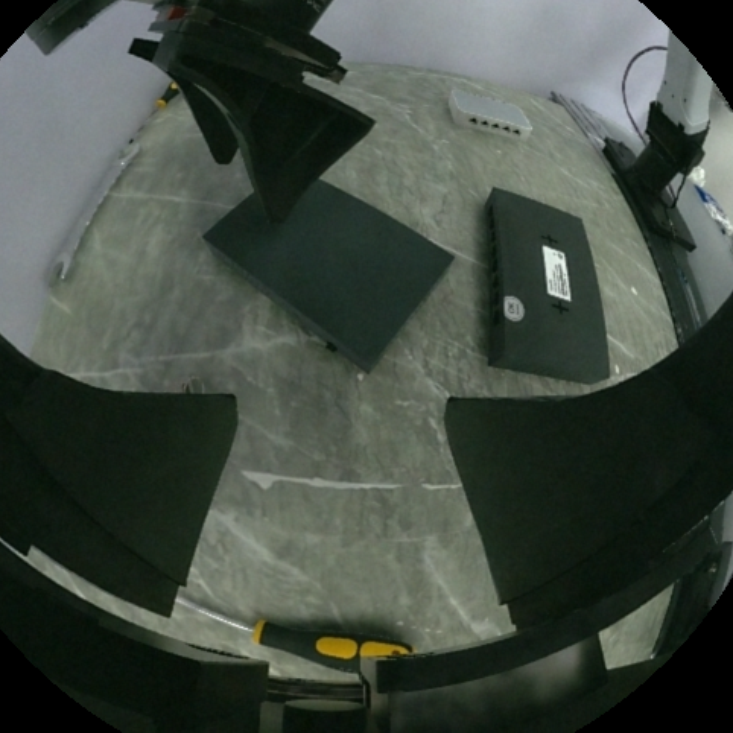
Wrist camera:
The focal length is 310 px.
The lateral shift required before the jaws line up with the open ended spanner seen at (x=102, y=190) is 299 mm left.
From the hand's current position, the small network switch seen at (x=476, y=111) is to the right.
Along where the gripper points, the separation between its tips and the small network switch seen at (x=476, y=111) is 310 mm.
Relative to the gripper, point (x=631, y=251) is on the right.
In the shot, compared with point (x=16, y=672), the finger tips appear higher.
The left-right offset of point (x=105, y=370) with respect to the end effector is 196 mm left.
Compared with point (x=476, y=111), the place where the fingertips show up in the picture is lower.
